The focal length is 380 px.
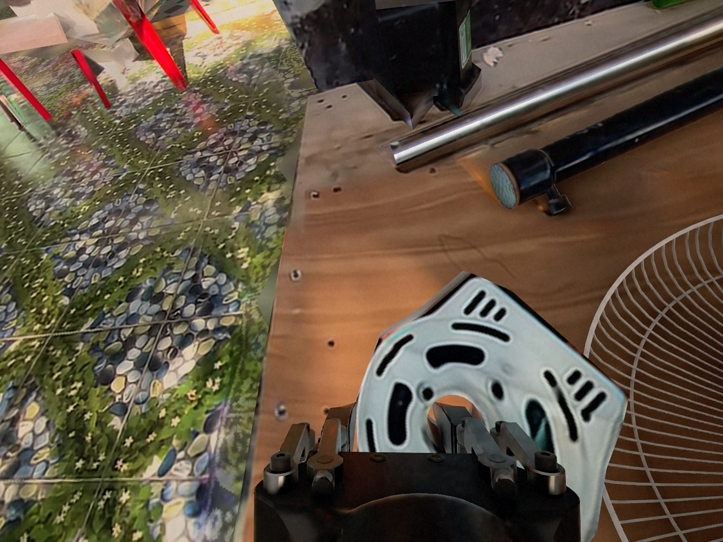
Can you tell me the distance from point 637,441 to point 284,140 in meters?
1.590

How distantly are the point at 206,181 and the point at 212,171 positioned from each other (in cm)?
6.0

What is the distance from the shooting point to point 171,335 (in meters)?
1.094

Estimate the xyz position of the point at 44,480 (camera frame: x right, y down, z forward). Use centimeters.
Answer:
(-77.3, 51.1, 92.0)

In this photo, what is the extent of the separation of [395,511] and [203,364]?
1048mm

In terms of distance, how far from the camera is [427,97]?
51.4cm

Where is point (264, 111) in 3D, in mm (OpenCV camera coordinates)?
(-466, -768, 1814)

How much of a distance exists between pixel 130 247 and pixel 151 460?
33.10 inches

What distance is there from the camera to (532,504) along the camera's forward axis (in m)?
0.102

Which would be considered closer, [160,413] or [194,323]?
[160,413]

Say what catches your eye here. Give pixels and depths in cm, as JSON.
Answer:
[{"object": "white wire basket", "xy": [655, 247], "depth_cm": 27.8}, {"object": "black pipe", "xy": [547, 161], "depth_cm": 35.8}, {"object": "steel tube", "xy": [654, 51], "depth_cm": 43.3}]

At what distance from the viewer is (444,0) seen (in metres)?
0.416

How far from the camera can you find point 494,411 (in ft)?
0.626

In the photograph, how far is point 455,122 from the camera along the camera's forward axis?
453mm

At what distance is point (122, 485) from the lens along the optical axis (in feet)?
2.838

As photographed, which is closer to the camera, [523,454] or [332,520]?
[332,520]

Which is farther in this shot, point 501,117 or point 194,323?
point 194,323

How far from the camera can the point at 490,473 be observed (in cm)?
10.9
